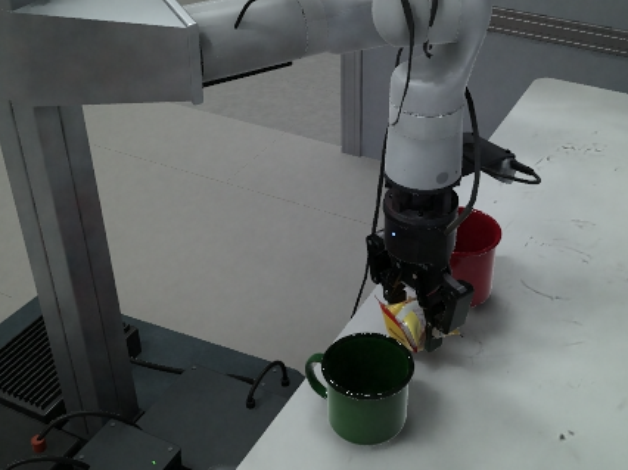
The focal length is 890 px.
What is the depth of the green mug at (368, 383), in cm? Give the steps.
Real size ≈ 10.9 cm
Edge pixels: (344, 337), (395, 435)
Size in the image = √((395 − 344)² + (435 − 337)²) = 110 px
Depth = focal length × real size ÷ size in the image = 890 × 10.9 ÷ 110 = 88.2 cm
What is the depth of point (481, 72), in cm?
217.0
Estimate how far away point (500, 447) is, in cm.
89.0
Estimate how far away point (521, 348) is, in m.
1.011
